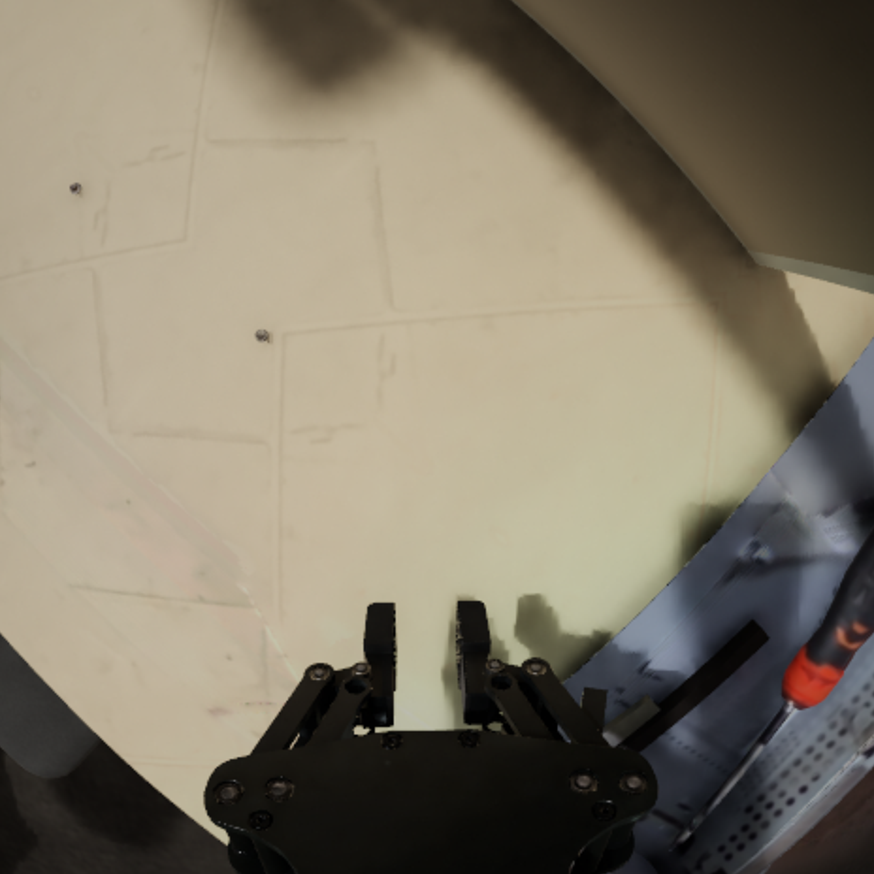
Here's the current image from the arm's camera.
is the thin black strip more right than the gripper fingers
(Y/N)

Y

What about point <417, 601>, within 100 millimetres of the jaw tips? (Y/N)

Y

I need to line up with point <782, 398>. How far sideways?

Right: 147 millimetres

To point the jaws dead-on at point <407, 200>, how much should they move horizontally and vertically in the end effector's frame?

Left: 5 millimetres and up: 114 millimetres

From the fingertips, how far forward (along the gripper axis) is point <782, 398>?

73 millimetres

Tell me the distance from the camera to the thin black strip.

219 millimetres

